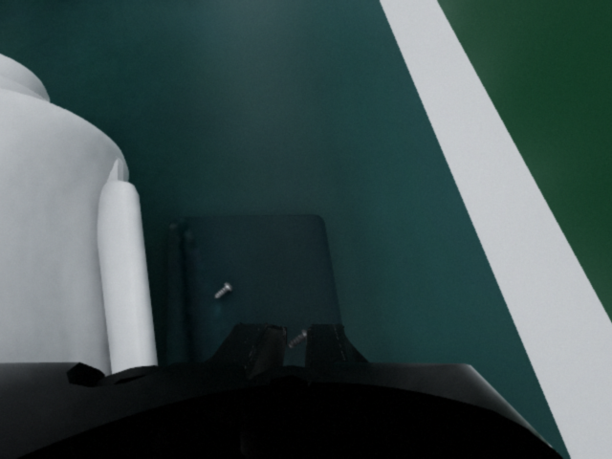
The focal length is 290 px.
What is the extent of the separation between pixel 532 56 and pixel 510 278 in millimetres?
149

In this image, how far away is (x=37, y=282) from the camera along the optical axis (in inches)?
2.88

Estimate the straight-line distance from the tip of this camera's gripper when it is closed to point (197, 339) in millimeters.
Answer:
48

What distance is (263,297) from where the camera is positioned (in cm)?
12.5

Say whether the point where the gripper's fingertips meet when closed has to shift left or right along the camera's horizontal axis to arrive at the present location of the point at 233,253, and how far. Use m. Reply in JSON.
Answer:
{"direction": "left", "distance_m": 0.030}

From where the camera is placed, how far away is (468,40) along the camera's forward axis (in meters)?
0.185

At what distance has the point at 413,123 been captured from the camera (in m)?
0.161

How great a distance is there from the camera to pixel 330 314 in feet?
0.397

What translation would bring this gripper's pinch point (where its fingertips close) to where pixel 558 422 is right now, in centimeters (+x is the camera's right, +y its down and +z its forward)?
(9.5, 3.6, 0.6)

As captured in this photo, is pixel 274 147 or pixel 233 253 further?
pixel 274 147

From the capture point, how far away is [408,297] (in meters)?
0.124

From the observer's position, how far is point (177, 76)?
0.184m

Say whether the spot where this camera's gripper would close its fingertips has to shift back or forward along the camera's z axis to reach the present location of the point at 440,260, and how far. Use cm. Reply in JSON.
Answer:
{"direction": "forward", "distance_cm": 3.3}

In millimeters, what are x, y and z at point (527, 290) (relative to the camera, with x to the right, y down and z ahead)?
(96, 26, 122)

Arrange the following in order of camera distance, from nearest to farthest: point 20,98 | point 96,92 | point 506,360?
point 20,98, point 506,360, point 96,92

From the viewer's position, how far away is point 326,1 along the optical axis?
207 mm

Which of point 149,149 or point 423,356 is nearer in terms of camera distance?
point 423,356

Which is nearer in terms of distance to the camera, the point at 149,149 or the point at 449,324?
the point at 449,324

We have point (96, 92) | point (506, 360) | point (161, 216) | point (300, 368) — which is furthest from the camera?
point (96, 92)

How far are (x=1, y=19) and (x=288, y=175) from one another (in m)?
0.240

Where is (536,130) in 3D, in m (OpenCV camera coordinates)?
(0.127, -0.054, 0.155)

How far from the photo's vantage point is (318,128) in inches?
6.41

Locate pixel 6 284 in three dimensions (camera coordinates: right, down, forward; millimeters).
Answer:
(-66, 12, 68)

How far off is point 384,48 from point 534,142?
0.345 feet

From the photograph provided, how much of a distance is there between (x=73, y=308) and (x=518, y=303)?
156mm

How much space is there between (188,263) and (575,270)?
171 mm

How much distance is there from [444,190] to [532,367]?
8.3 cm
